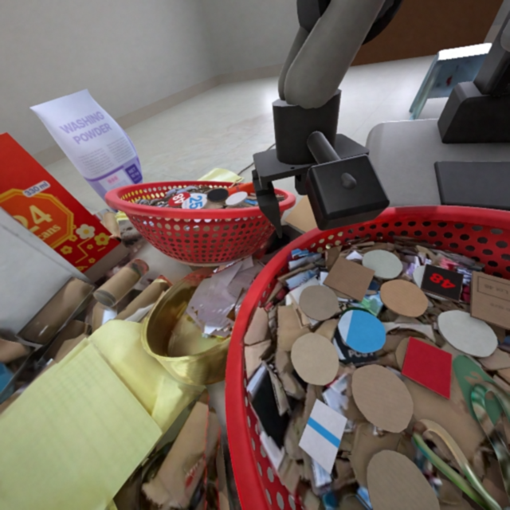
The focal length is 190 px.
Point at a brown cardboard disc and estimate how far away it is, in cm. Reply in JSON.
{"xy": [321, 358], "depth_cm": 24.4}
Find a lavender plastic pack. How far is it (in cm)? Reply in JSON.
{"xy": [89, 143], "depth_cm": 67.3}
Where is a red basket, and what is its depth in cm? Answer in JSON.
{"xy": [112, 197], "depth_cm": 37.0}
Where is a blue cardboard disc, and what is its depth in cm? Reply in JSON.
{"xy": [371, 332], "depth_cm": 24.7}
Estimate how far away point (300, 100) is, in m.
0.14
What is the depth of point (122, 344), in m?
0.36
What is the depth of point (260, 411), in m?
0.23
